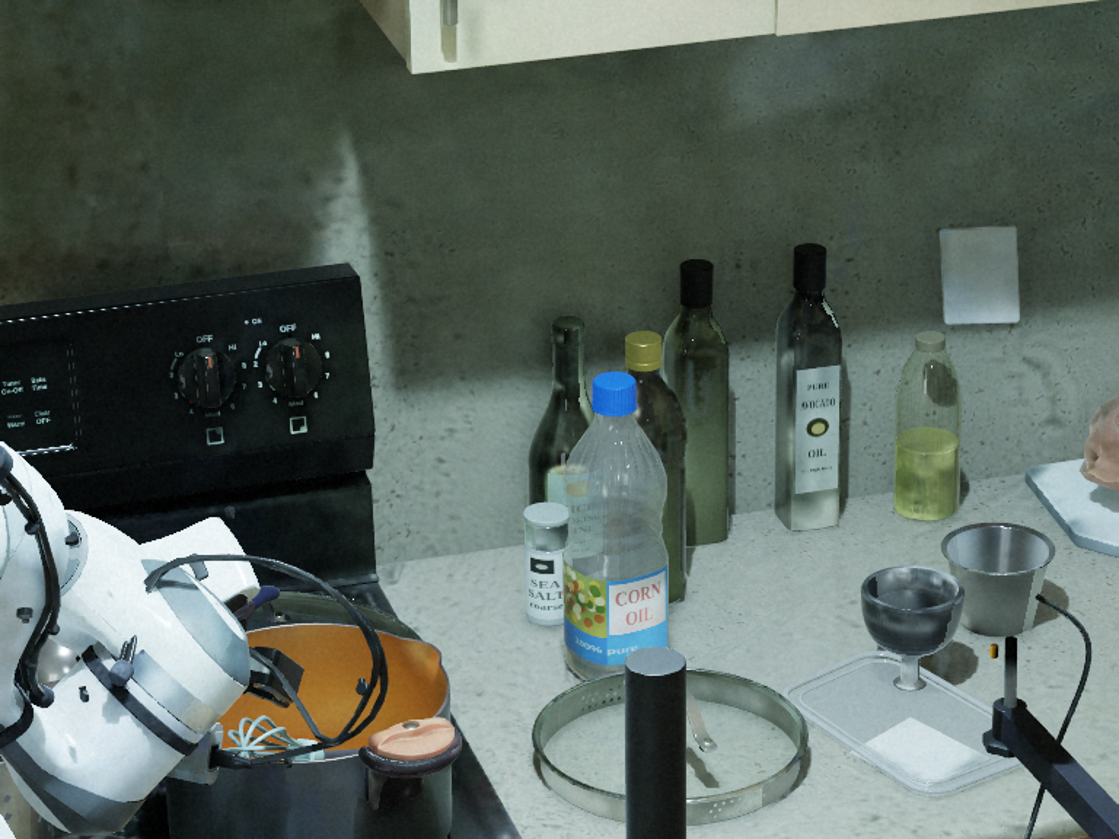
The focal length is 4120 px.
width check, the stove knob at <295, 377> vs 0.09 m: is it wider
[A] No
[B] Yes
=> [A] No
